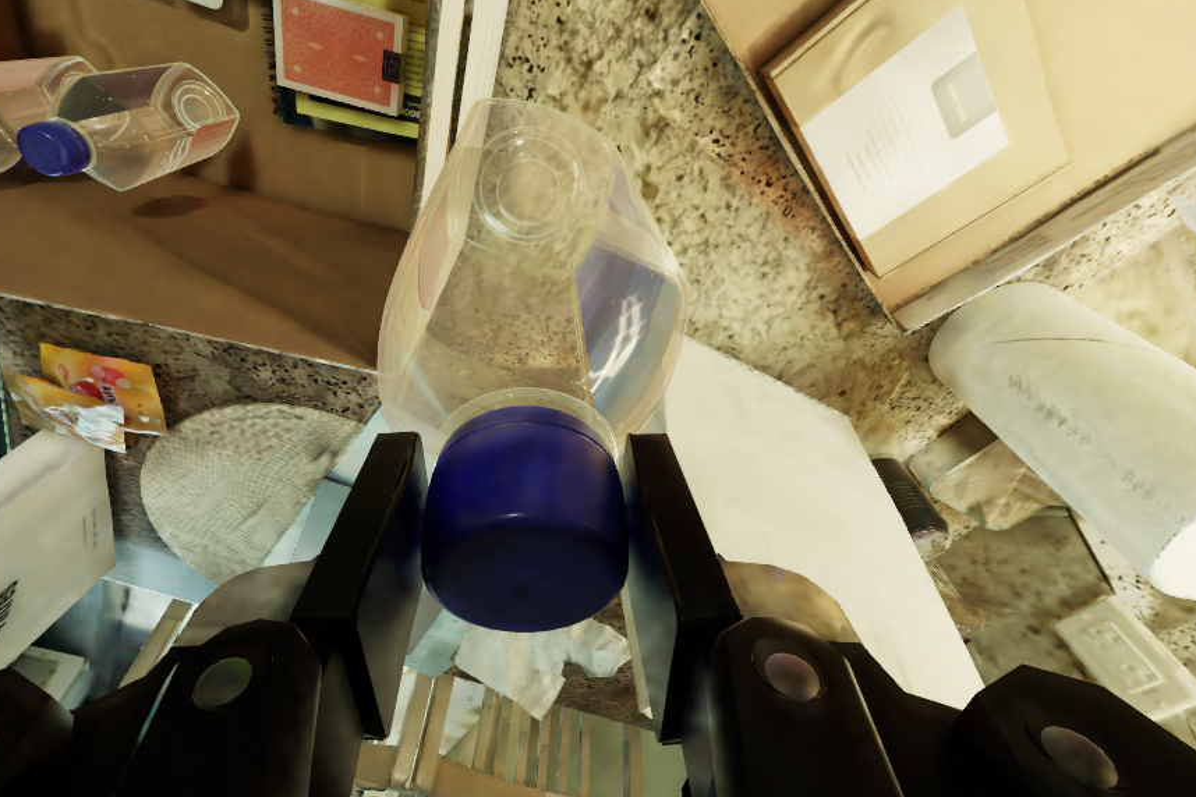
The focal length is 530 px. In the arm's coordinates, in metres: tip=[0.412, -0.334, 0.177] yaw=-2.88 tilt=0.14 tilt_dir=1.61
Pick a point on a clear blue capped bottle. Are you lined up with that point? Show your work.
Clear blue capped bottle: pixel (483, 323)
Spot straight below the gripper: (546, 209)
Gap right in the picture: about -0.008 m
Gap up in the picture: about 0.021 m, after correcting for the viewing angle (in raw pixels, the point is below the landing spot)
Picture right, in the arm's axes = (cos(yaw), sin(yaw)) = (cos(-2.88), sin(-2.88)) = (-0.966, -0.259)
Picture up, in the arm's axes = (-sin(yaw), cos(yaw)) = (0.259, -0.966)
Move = gap right * picture right + gap up * picture up = -0.008 * (-0.966, -0.259) + 0.021 * (0.259, -0.966) = (0.013, -0.018) m
Goal = tip + move = (0.412, -0.334) + (0.013, -0.018) = (0.425, -0.352) m
Length of the move = sqrt(0.013^2 + (-0.018)^2) = 0.022 m
Lined up (within 0.02 m)? 0.022 >= 0.02, so no
